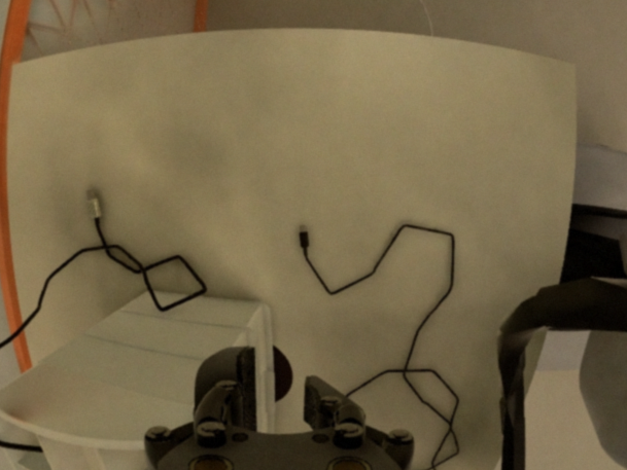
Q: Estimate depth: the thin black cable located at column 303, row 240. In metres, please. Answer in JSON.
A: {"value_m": 0.386}
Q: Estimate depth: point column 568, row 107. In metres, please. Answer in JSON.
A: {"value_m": 0.327}
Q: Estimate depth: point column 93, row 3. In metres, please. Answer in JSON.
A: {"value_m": 0.576}
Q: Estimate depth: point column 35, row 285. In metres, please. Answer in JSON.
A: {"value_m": 0.459}
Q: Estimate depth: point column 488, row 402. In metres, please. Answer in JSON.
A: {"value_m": 0.408}
